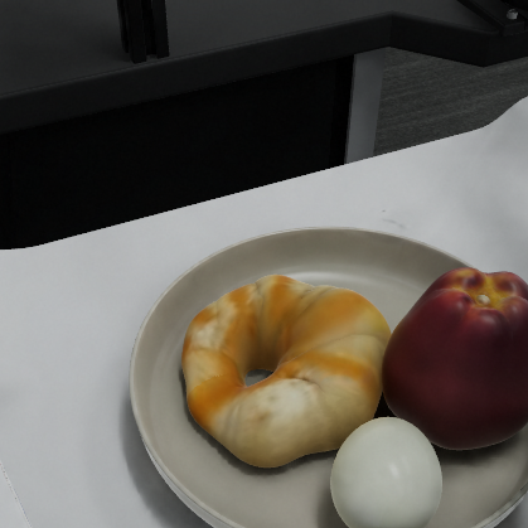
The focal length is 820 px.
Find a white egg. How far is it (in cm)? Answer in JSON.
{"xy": [387, 456], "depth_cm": 33.9}
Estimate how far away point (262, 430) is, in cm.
37.6
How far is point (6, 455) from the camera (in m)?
0.40
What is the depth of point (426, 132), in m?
1.95
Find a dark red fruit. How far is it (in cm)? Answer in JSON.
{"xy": [473, 392], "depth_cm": 36.0}
